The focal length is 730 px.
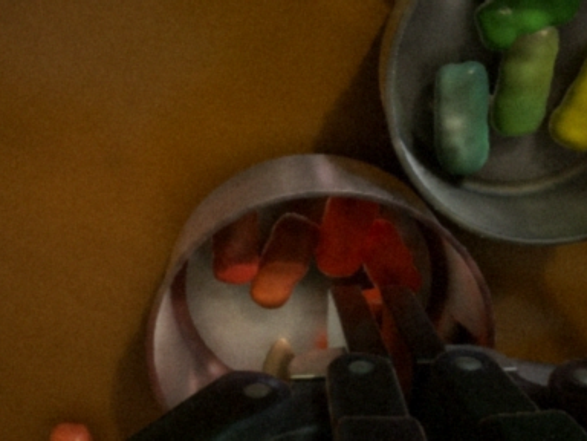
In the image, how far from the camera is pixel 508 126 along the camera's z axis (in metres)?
0.158

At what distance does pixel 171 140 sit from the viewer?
0.542 feet

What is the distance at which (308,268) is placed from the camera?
0.563 ft

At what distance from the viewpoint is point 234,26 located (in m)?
0.157

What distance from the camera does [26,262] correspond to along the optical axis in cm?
17.4

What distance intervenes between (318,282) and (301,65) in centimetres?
5.3

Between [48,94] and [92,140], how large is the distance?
14 mm

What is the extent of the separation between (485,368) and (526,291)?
6.8 cm

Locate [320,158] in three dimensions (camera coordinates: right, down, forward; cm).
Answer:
(0.6, -1.4, 16.2)

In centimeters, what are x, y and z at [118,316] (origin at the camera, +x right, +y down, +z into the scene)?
(-4.4, 2.4, 18.1)

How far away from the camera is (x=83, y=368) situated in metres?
0.186

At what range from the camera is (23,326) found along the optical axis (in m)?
0.180

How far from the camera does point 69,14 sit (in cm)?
15.4

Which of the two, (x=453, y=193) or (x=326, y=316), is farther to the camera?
(x=326, y=316)

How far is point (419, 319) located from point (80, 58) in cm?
9.1

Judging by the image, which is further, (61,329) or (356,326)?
(61,329)
